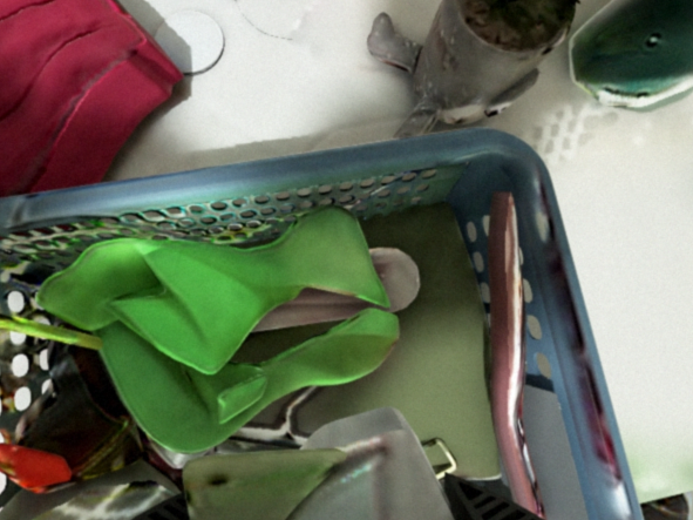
Input: How far back from the lens is the bright green cloth near (x=187, y=407)? Answer in centimetres.
Output: about 12.3 cm
Input: How far back from the lens is the small plant near (x=480, y=60)? Answer in centimetres.
Output: about 16.1 cm
Input: How far back from the lens is the point at (x=494, y=92)? Answer in centimetres.
Output: about 18.2 cm
Input: How far back from the lens is the point at (x=43, y=110)? Answer in centimetres.
Output: about 16.0 cm
Input: How far back from the lens is the point at (x=419, y=215)? Answer in centimetres.
Output: about 18.5 cm
